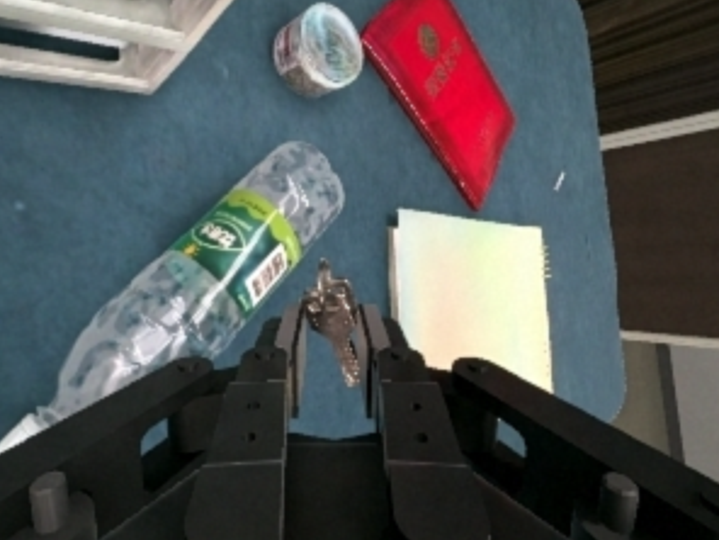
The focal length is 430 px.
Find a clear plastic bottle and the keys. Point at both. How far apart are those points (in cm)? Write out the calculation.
Clear plastic bottle: at (122, 351), depth ≈ 19.6 cm
Keys: at (338, 317), depth ≈ 14.7 cm
Gap across the image ≈ 10.1 cm
Depth gap = 19.6 − 14.7 = 4.9 cm
Distance = √(gap across the image² + depth gap²) = √(10.1² + 4.9²) = 11.2 cm
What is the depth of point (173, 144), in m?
0.274
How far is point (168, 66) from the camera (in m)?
0.234
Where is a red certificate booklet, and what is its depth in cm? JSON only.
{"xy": [404, 32], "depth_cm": 41.4}
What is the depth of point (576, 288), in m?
0.641
